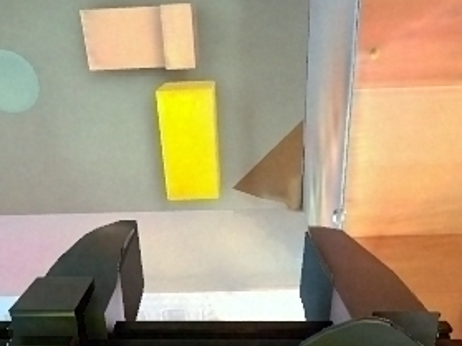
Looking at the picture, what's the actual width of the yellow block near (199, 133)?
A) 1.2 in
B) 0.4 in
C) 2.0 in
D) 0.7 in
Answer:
A
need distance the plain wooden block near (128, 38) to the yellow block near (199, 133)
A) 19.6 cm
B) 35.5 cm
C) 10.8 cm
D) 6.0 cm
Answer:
D
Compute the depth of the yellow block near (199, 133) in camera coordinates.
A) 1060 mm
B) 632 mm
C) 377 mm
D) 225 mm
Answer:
D
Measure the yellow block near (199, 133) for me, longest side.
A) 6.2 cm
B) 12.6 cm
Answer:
A
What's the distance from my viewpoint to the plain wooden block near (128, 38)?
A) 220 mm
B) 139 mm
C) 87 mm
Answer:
A
